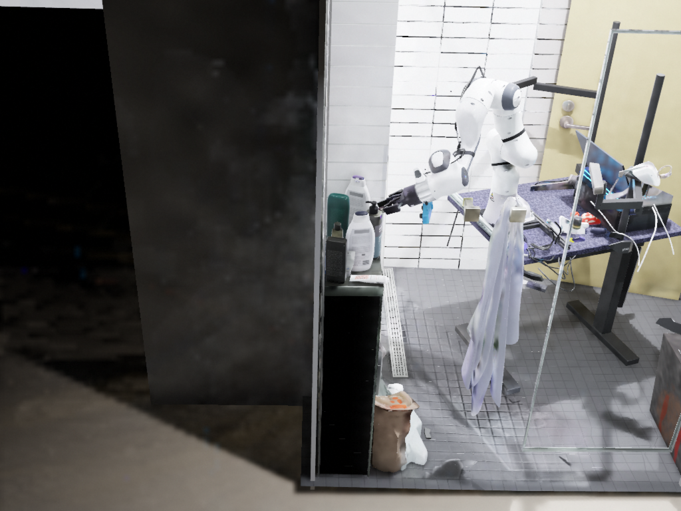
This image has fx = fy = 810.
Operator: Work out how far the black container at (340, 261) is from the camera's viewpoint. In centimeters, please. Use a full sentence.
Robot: Looking through the camera, the black container at (340, 261) is about 276 centimeters away.
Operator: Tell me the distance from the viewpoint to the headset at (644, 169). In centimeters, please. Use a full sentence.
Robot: Seen from the camera, the headset at (644, 169) lies at a depth of 314 centimeters.
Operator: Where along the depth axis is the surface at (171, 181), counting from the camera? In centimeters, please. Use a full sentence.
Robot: The depth of the surface at (171, 181) is 309 centimeters.
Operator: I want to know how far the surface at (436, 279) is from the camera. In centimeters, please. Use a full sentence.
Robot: By my estimate, the surface at (436, 279) is 452 centimeters from the camera.
